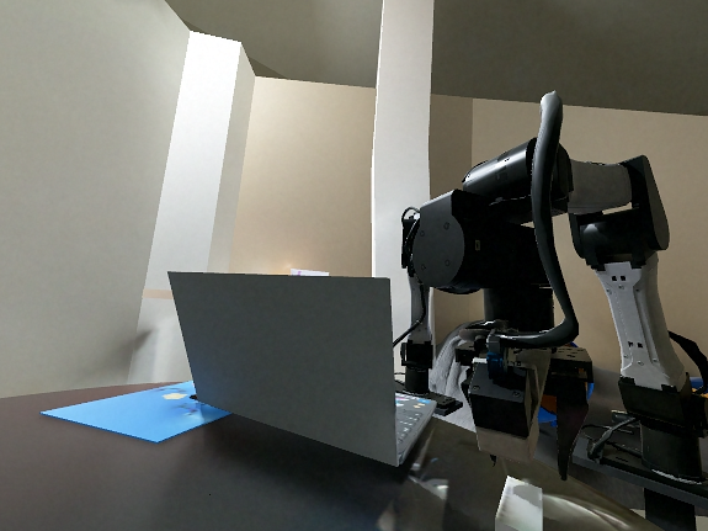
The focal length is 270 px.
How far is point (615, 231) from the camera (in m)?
0.367
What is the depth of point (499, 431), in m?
0.155
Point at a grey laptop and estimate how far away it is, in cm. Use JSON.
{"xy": [336, 343], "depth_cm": 28.4}
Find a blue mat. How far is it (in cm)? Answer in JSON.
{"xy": [172, 407], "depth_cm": 42.0}
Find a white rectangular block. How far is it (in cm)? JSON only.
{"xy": [522, 530], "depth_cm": 19.4}
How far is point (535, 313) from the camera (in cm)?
22.0
